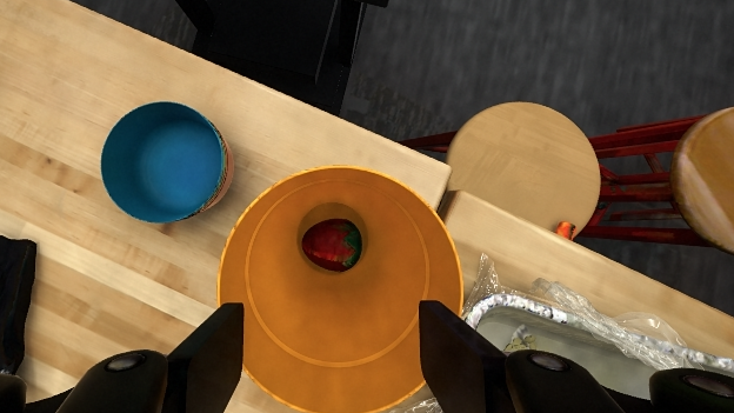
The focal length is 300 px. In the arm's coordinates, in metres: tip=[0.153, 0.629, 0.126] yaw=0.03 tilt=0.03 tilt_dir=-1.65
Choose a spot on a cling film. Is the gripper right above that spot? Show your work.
Cling film: at (638, 344)
Where the gripper would land: (328, 255)
Offset right in the picture ≈ 0.262 m
Offset up in the picture ≈ -0.079 m
Picture right, in the arm's axes = (cos(yaw), sin(yaw)) = (cos(0.03), sin(0.03)) = (1.000, 0.030)
Picture up, in the arm's axes = (-sin(yaw), cos(yaw)) = (-0.030, 1.000)
Move = offset right × picture right + offset up × picture up = 0.262 × (1.000, 0.030) + (-0.079) × (-0.030, 1.000) = (0.264, -0.071) m
Goal = tip + move = (0.153, 0.629) + (0.264, -0.071) = (0.417, 0.558) m
Distance to move = √(0.264² + (-0.071)²) = 0.273 m
Lined up (within 0.02 m)? 0.273 ≥ 0.02, so no
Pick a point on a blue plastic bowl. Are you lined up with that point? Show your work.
Blue plastic bowl: at (146, 146)
Where the gripper would land: (328, 255)
Offset right in the picture ≈ -0.201 m
Offset up in the picture ≈ 0.100 m
Picture right, in the arm's axes = (cos(yaw), sin(yaw)) = (cos(0.03), sin(0.03)) = (1.000, 0.030)
Picture up, in the arm's axes = (-sin(yaw), cos(yaw)) = (-0.030, 1.000)
Move = offset right × picture right + offset up × picture up = -0.201 × (1.000, 0.030) + 0.100 × (-0.030, 1.000) = (-0.204, 0.094) m
Goal = tip + move = (0.153, 0.629) + (-0.204, 0.094) = (-0.051, 0.723) m
Distance to move = √((-0.204)² + 0.094²) = 0.225 m
Lined up (within 0.02 m)? 0.225 ≥ 0.02, so no
